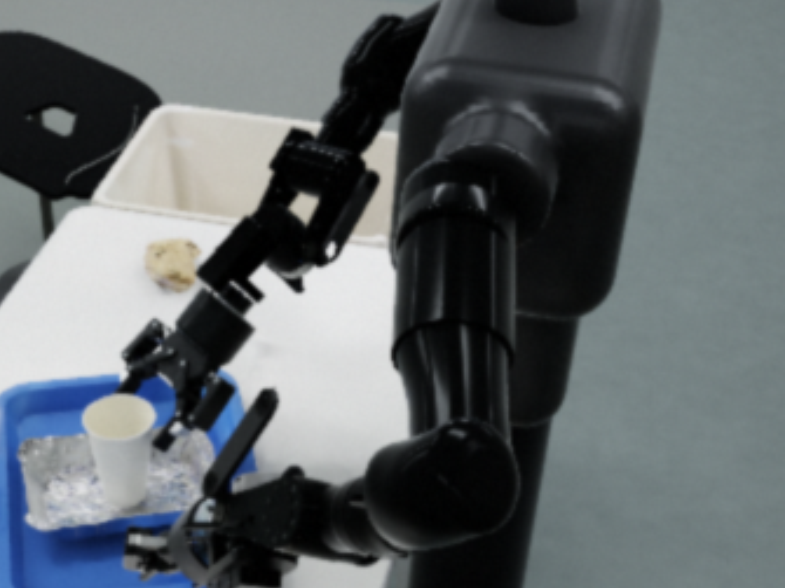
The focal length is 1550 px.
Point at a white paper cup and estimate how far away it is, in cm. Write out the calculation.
Pixel: (132, 434)
Endpoints: (112, 395), (143, 498)
Apparent size = √((143 - 112)² + (498 - 395)²) = 108 px
Physical size ≈ 12.0 cm
Depth = focal length · physical size / apparent size = 1550 · 12.0 / 108 = 172.2 cm
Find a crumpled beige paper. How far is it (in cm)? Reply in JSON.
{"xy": [167, 263], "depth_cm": 205.3}
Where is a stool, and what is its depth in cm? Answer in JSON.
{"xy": [22, 148], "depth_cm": 286.9}
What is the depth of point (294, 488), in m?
1.15
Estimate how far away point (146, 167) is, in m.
2.43
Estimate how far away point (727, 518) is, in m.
2.83
